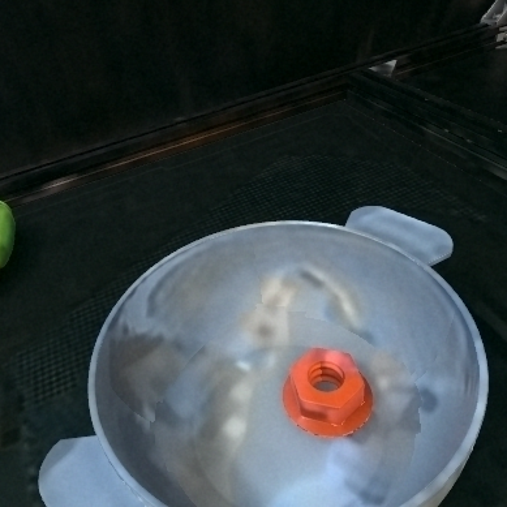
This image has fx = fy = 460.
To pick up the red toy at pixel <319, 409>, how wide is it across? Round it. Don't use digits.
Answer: Three centimetres.
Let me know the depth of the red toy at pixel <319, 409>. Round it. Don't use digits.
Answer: Sixteen centimetres.
